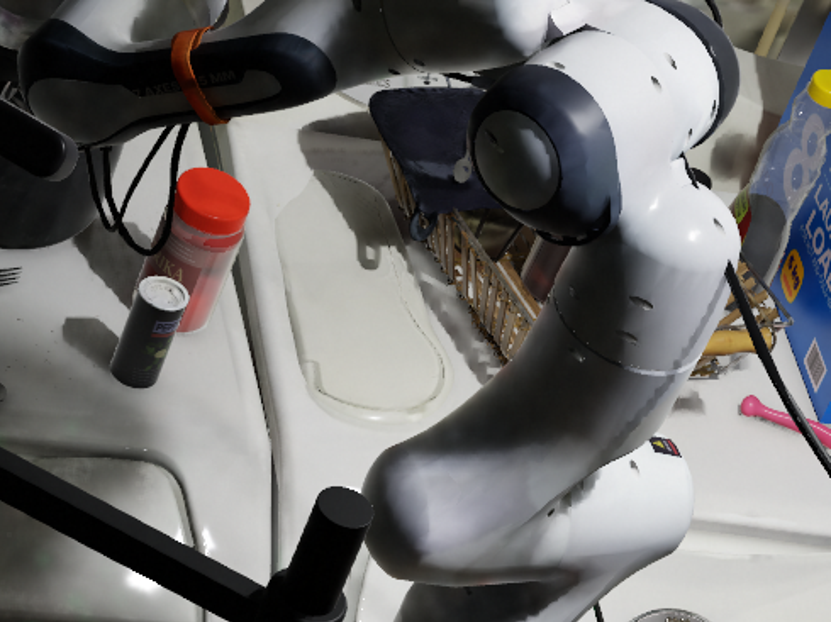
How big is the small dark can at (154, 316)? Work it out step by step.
True size ≈ 9.6 cm
Opposite edges: (129, 386), (169, 278)
Apparent size = √((169 - 129)² + (386 - 278)²) = 115 px
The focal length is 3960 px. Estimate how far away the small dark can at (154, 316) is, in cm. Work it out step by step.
Depth = focal length · true size / apparent size = 3960 · 9.6 / 115 = 330.6 cm
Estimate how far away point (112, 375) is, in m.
3.182
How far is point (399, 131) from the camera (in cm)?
334.8
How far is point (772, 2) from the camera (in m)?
3.999
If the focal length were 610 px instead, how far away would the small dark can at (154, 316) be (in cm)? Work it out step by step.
Depth = focal length · true size / apparent size = 610 · 9.6 / 115 = 50.9 cm
